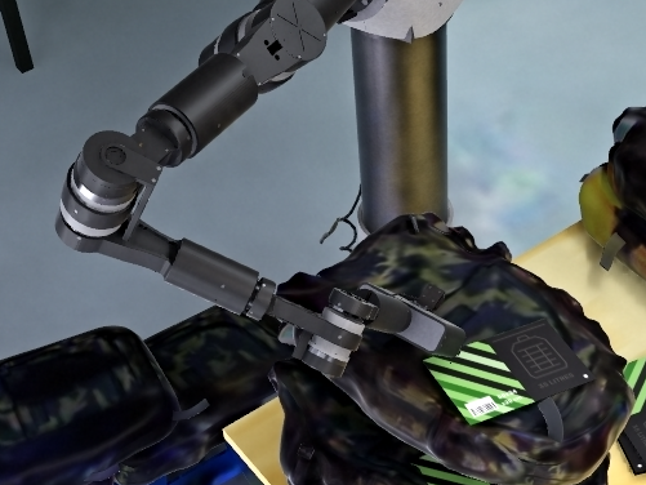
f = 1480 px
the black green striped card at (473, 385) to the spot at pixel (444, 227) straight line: 0.38 meters
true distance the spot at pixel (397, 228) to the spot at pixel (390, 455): 0.35 meters
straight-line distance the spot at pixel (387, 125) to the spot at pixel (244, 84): 0.65 meters
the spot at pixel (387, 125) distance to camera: 2.51 meters
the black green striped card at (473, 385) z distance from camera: 2.01 meters
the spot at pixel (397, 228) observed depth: 2.29 meters
